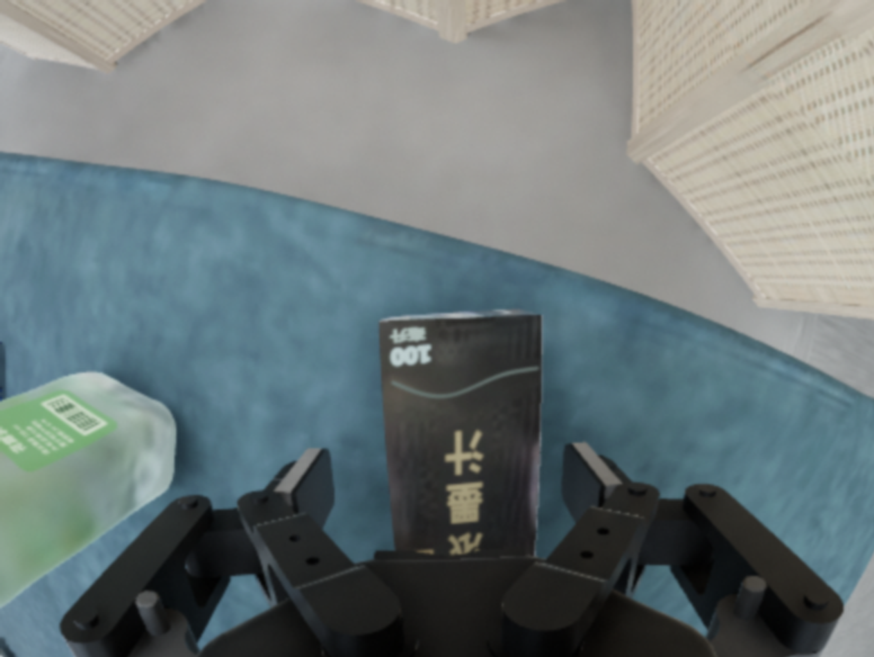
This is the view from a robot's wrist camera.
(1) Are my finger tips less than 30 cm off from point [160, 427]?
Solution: Yes.
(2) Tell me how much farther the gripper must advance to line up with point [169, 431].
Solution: About 11 mm, forward only.
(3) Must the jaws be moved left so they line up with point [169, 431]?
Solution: Yes.
